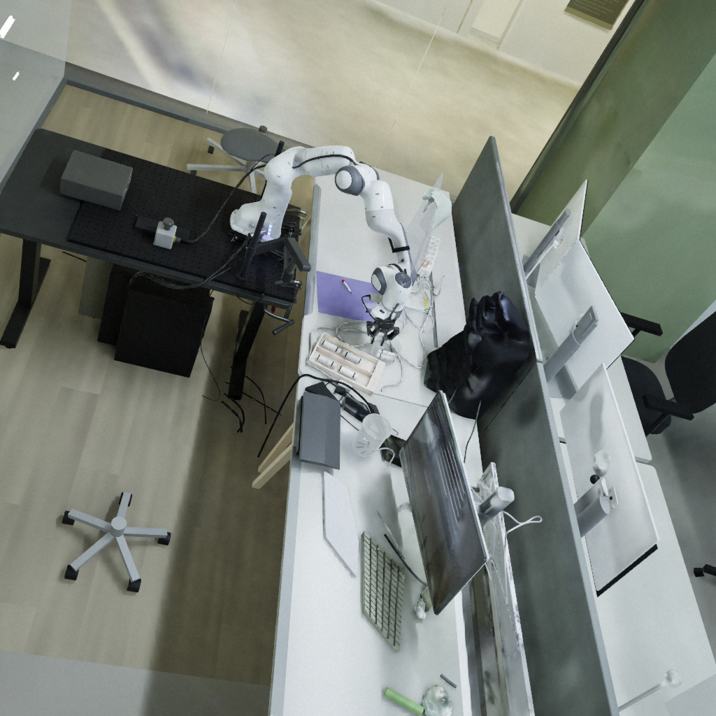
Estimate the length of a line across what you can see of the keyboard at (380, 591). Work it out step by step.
Actual size ~ 13.8 cm
Edge pixels: (361, 592), (403, 591)
Apparent size = sqrt((403 - 361)**2 + (592 - 591)**2) = 42 px
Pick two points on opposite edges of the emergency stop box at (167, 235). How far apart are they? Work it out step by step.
Actual size ~ 12.0 cm
Edge pixels: (164, 248), (172, 220)
Apparent size = sqrt((172 - 164)**2 + (248 - 220)**2) = 29 px
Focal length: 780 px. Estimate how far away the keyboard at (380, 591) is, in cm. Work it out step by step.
Depth = focal length * actual size / apparent size = 780 * 13.8 / 42 = 256.3 cm
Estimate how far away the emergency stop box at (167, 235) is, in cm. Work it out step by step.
Depth = focal length * actual size / apparent size = 780 * 12.0 / 29 = 322.8 cm
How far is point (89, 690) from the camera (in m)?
2.661
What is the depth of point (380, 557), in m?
2.533
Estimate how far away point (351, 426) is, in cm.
289.6
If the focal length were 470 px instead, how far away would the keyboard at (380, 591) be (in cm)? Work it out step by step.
Depth = focal length * actual size / apparent size = 470 * 13.8 / 42 = 154.4 cm
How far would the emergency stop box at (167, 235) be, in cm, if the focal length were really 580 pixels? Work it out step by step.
Depth = focal length * actual size / apparent size = 580 * 12.0 / 29 = 240.0 cm
